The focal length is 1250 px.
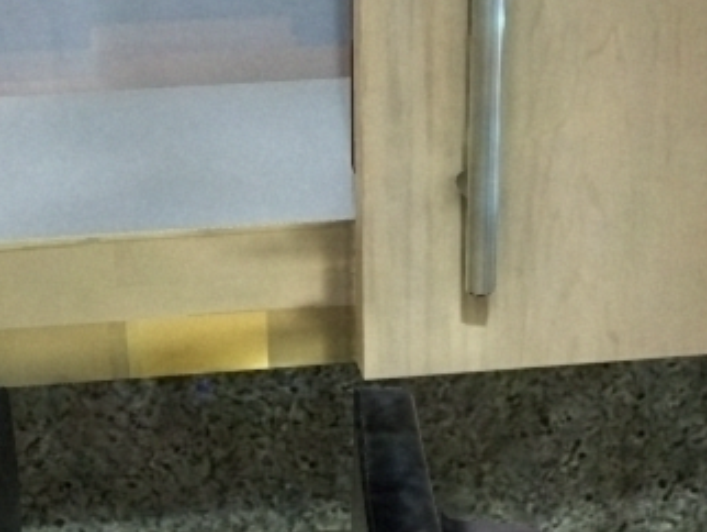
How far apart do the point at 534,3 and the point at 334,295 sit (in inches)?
5.86

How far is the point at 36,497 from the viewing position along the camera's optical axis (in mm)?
870

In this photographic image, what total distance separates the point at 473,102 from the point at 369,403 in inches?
13.75

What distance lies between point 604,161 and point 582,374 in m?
0.40

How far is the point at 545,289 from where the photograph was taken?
0.54m

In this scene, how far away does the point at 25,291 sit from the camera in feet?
1.72

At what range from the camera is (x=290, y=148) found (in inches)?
25.31

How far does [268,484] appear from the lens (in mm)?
895

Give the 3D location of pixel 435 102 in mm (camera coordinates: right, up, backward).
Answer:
(33, 65, -505)

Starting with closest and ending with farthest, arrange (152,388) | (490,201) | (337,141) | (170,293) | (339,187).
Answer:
(490,201) → (170,293) → (339,187) → (337,141) → (152,388)

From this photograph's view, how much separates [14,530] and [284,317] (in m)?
0.40

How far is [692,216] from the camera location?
541mm

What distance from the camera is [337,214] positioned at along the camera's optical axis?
21.37 inches

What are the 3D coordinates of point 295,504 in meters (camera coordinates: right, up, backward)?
(-0.042, -0.173, -0.904)

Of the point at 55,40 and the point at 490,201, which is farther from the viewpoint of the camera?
the point at 55,40

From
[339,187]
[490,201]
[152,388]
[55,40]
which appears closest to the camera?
[490,201]

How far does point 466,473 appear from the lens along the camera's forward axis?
3.008 feet

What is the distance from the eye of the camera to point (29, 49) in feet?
2.49

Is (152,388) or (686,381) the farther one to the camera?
(686,381)

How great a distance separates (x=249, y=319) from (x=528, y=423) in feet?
1.35

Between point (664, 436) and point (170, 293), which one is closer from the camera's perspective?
point (170, 293)

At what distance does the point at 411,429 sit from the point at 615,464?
0.83 meters

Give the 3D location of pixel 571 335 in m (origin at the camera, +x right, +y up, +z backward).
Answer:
(0.095, -0.030, -0.552)
